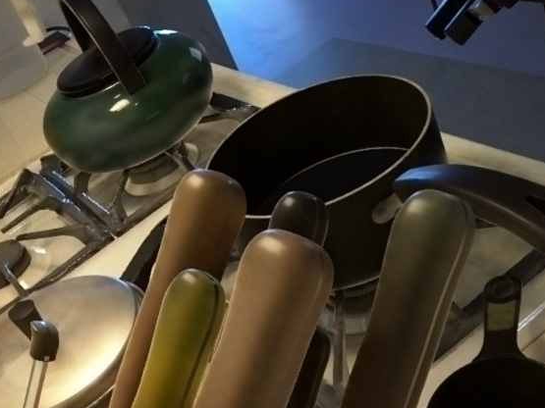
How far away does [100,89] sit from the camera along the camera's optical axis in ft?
2.973

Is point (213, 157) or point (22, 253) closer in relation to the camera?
point (213, 157)

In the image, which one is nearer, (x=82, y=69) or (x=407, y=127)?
(x=407, y=127)

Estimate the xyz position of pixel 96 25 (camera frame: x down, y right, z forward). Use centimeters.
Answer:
(-18.8, -18.4, 85.9)

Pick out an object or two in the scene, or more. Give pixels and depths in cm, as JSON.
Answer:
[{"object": "dark green kettle", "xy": [116, 126], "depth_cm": 88.7}, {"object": "utensil", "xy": [43, 331], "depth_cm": 28.4}]

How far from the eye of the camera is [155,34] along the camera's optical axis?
97.8cm

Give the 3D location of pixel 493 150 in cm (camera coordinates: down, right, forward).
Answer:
(-4.6, 18.8, 73.9)

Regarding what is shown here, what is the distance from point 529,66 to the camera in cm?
266.3

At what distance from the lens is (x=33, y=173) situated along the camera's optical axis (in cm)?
106.9

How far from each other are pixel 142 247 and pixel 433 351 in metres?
0.451

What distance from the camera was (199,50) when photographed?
0.955 meters

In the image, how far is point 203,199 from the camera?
295 mm

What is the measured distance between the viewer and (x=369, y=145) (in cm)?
74.6

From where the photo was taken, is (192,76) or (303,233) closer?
(303,233)

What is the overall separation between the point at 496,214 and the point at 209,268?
0.217 meters

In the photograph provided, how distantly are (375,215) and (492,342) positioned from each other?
119mm

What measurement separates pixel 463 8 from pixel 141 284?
37.3 cm

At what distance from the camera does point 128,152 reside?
904 mm
